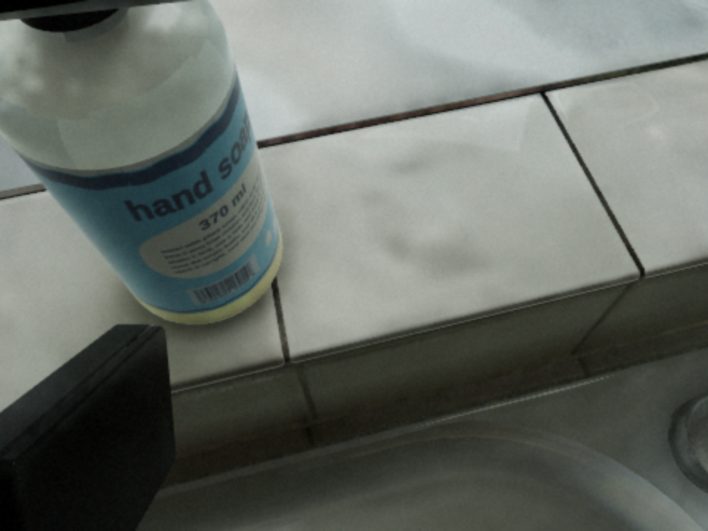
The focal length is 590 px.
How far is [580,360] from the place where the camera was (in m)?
0.323

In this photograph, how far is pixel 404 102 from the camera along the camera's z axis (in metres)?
0.294

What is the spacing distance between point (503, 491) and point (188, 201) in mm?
267

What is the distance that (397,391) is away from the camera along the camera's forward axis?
301 mm

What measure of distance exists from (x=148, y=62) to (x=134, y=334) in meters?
0.087

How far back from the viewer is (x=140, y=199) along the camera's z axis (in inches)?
6.39

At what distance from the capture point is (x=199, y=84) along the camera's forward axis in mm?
148

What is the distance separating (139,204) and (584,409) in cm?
25.1

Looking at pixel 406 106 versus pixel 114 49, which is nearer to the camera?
pixel 114 49

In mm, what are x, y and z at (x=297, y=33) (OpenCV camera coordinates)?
(-31, -125, 319)

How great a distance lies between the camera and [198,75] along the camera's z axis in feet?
0.485

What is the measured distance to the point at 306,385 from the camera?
0.264 metres

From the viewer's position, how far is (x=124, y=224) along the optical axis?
172 millimetres

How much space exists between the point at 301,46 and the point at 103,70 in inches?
7.56

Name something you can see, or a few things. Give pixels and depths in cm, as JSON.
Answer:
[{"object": "soap bottle", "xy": [130, 183], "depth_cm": 15.6}]

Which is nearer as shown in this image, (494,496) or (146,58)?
(146,58)

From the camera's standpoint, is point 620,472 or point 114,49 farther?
point 620,472

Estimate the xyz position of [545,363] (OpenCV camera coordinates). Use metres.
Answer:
(0.105, 0.054, 0.322)
